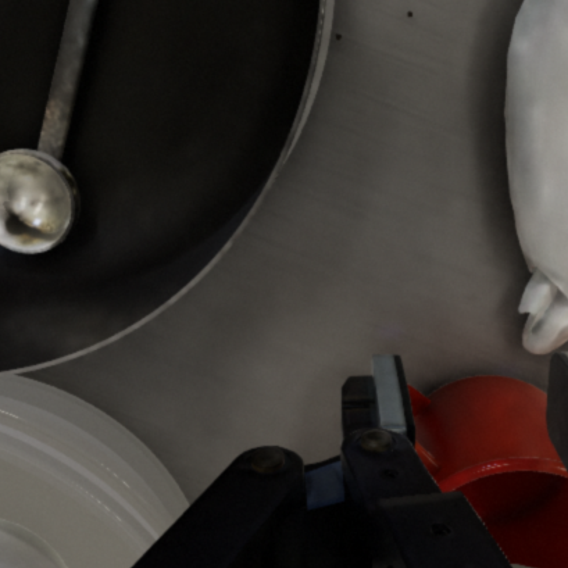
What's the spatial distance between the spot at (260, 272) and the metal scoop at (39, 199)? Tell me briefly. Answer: From the spot at (260, 272) to the metal scoop at (39, 199) it is 10.0 cm.
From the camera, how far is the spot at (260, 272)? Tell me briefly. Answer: The spot at (260, 272) has a depth from the camera of 31.8 cm.
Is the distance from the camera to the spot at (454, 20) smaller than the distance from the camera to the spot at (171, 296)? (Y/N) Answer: N
